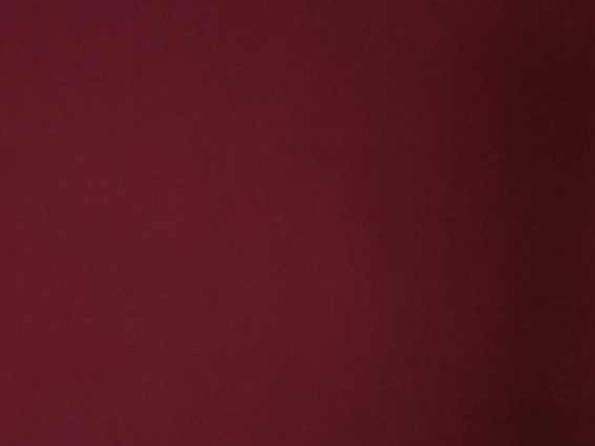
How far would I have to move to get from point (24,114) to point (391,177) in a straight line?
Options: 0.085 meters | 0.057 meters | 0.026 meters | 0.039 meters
0.026 meters
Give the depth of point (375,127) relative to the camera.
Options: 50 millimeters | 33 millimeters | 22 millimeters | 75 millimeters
75 millimeters
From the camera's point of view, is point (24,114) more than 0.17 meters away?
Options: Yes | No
No
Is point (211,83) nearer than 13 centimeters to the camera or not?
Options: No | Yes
Yes
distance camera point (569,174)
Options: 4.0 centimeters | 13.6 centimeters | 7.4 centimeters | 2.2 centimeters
7.4 centimeters
